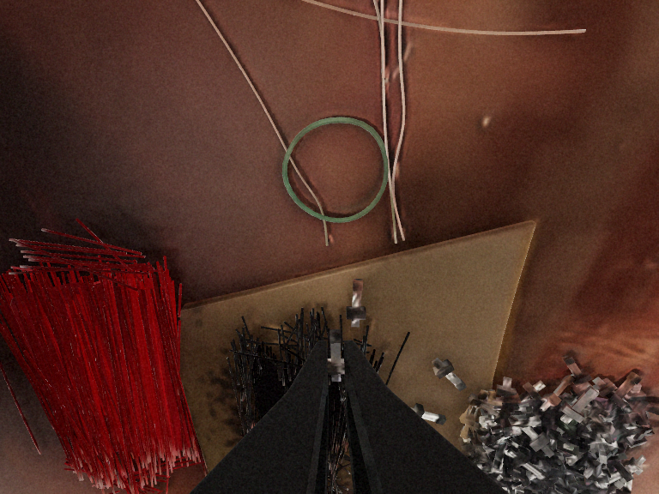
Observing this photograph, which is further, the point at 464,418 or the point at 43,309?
the point at 464,418

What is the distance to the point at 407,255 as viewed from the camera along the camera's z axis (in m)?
0.12

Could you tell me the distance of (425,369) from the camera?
0.14 m

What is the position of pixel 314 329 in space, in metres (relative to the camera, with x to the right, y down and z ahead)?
(-0.006, 0.031, 0.125)

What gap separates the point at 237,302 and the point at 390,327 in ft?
0.20

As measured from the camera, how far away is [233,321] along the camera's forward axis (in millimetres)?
130

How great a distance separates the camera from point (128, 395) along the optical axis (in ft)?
0.47

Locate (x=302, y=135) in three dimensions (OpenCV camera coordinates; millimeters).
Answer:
(-8, -34, 103)

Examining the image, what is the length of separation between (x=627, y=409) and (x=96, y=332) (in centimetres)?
22.7

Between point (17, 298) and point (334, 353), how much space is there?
0.11 m

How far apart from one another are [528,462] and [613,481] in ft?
0.17

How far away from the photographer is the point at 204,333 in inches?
5.20

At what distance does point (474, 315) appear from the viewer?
0.13 m

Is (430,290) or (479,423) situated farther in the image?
(479,423)

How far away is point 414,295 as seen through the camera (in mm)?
126

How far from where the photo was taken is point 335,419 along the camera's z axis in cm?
15.0

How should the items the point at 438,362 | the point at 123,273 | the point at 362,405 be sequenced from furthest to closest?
the point at 438,362
the point at 123,273
the point at 362,405
